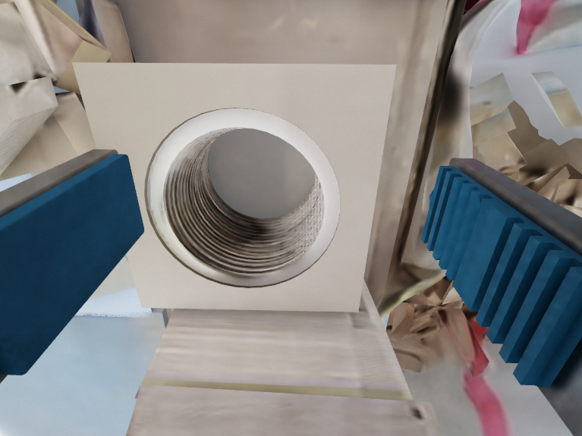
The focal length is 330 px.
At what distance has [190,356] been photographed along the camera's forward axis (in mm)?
159

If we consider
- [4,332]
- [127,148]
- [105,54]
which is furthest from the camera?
[105,54]

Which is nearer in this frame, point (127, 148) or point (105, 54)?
point (127, 148)

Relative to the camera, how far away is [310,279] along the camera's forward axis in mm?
173

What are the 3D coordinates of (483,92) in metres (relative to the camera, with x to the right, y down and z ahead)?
(0.167, -0.106, 0.296)

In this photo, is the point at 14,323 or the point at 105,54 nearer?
the point at 14,323

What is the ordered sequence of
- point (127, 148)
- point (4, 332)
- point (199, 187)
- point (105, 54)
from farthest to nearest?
point (199, 187)
point (105, 54)
point (127, 148)
point (4, 332)

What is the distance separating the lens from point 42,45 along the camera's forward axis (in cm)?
15.7

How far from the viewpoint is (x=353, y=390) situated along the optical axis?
0.479ft

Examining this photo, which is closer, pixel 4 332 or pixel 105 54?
pixel 4 332

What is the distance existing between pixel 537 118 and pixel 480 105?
127 millimetres

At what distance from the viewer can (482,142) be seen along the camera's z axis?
32.9cm

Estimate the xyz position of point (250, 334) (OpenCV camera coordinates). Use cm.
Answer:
(-2.3, 6.5, 17.5)

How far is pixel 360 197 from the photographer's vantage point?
0.152 metres

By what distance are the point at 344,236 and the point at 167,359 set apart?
10.7 cm

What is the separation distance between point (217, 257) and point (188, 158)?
0.058 m

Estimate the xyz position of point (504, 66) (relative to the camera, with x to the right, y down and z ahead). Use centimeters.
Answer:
(17.3, -12.0, 27.7)

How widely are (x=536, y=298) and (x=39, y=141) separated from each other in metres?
0.221

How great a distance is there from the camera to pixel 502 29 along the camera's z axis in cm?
21.9

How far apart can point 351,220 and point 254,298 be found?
0.228ft

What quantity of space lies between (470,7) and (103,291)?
614mm

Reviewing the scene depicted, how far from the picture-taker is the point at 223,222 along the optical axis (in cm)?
22.8

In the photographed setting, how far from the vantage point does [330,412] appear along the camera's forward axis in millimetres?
129
